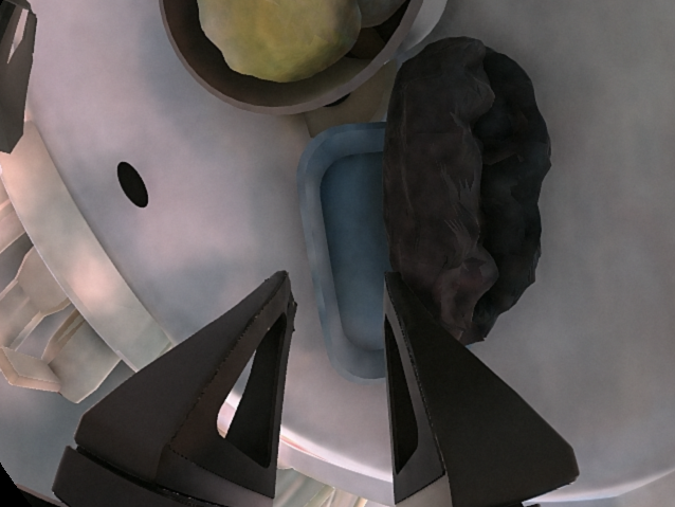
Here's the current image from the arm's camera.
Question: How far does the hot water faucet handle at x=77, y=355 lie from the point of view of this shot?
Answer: 10.9 centimeters

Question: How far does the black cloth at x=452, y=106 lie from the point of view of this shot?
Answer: 6.6 centimeters

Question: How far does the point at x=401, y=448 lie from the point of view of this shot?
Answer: 6.9 centimeters

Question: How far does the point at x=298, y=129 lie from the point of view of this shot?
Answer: 15.4 centimeters

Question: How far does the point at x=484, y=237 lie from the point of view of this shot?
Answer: 8.8 centimeters

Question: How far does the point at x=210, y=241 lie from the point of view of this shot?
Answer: 14.7 centimeters

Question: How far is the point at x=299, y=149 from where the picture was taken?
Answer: 15.7 centimeters

